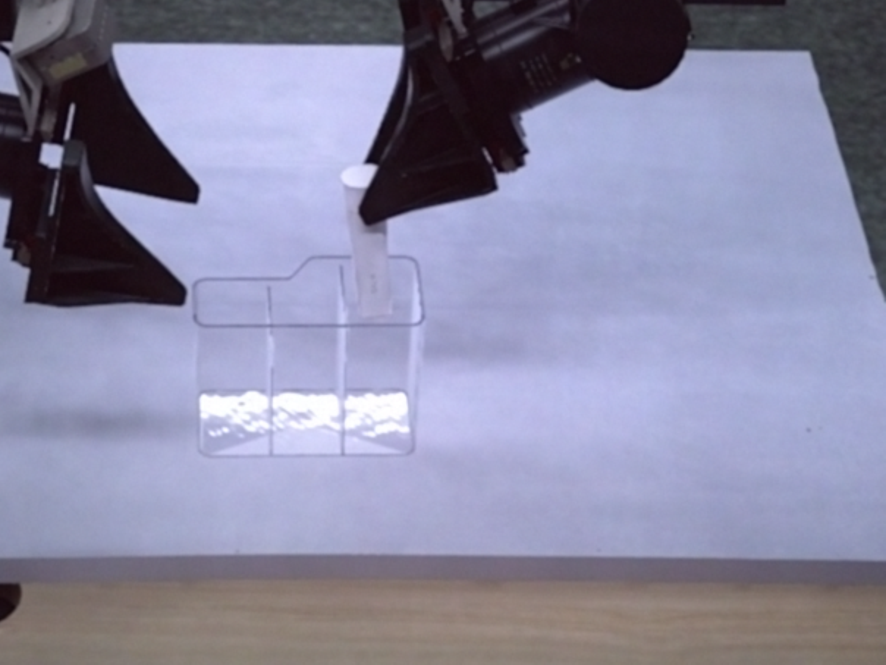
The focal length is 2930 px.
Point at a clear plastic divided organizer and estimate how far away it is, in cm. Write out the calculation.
Location: (277, 395)
Endpoints: (193, 357), (422, 355)
Size in pixels = sqrt((422 - 193)**2 + (357 - 355)**2) = 229 px
True size ~ 12.8 cm
Distance = focal length * true size / size in pixels = 2930 * 12.8 / 229 = 163.8 cm
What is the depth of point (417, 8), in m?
1.59
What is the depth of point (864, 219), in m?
2.90
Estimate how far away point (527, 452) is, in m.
1.69
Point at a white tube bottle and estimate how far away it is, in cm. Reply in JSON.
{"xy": [371, 244], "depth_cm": 162.9}
